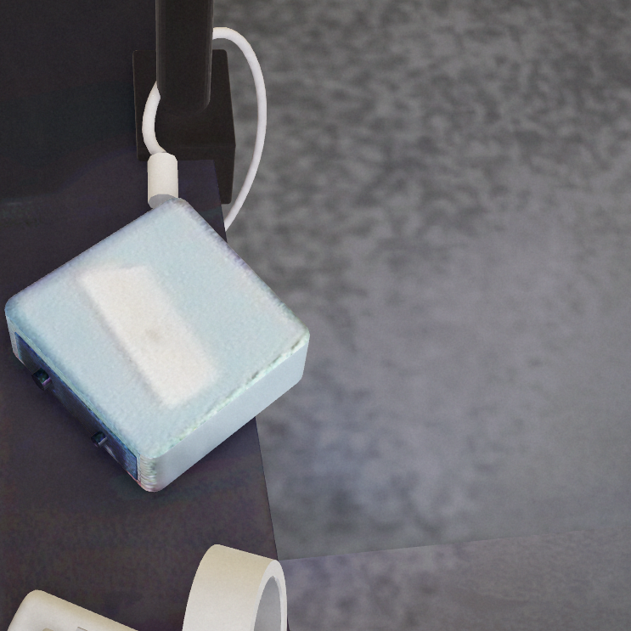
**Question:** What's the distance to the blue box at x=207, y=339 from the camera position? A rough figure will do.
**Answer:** 64 centimeters.

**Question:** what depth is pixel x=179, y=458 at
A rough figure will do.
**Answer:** 63 centimeters.

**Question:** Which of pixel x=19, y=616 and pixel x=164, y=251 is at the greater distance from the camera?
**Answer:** Pixel x=164, y=251.

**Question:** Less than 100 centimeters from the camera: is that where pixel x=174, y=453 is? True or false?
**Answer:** True.

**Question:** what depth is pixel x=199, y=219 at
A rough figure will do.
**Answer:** 68 centimeters.

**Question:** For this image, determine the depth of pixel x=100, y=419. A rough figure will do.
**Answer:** 62 centimeters.

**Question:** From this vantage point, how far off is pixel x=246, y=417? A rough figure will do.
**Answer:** 66 centimeters.

